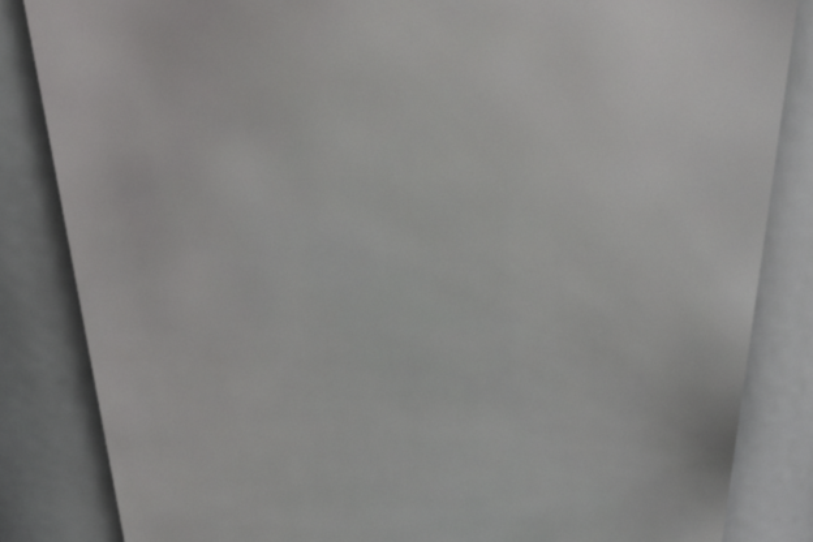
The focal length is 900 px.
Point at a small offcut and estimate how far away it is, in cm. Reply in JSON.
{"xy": [463, 228], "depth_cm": 9.4}
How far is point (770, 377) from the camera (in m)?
0.109
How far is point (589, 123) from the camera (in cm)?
9.0
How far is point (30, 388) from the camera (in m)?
0.106
